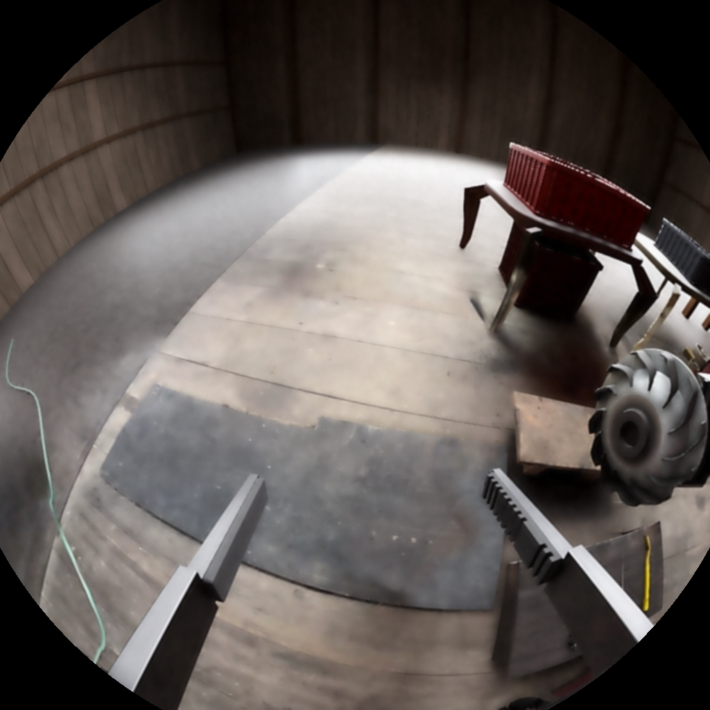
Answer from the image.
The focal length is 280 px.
What is the distance between the camera and the low table near 526,218? Roughly is fine.
23 inches.

How far away does the red crate near 616,224 sit from the point where this was shot? Roughly is fine.
20 inches.

Which has the lower depth value, the spot at 499,426 or the grey metal disc near 639,398?
The grey metal disc near 639,398.

